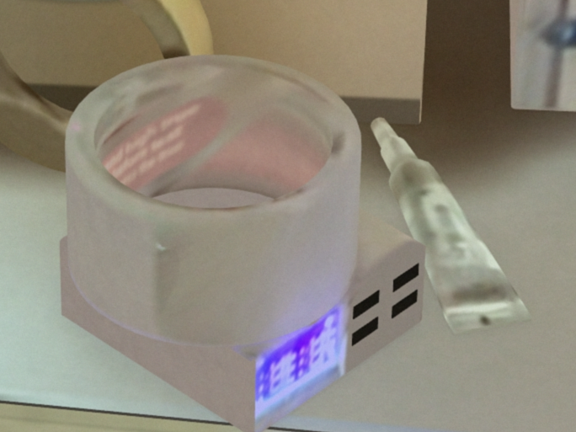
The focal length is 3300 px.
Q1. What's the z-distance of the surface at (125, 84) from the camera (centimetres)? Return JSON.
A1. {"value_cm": 106.2}

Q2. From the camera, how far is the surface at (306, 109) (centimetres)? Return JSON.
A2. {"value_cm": 106.2}

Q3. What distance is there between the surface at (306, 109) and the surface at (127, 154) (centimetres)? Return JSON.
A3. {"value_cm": 6.2}

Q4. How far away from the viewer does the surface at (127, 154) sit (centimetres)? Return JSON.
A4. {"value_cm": 107.5}

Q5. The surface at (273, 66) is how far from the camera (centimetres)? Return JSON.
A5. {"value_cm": 107.2}

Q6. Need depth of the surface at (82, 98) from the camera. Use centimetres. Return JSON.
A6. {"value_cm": 118.5}

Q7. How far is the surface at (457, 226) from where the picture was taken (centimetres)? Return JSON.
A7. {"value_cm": 112.3}

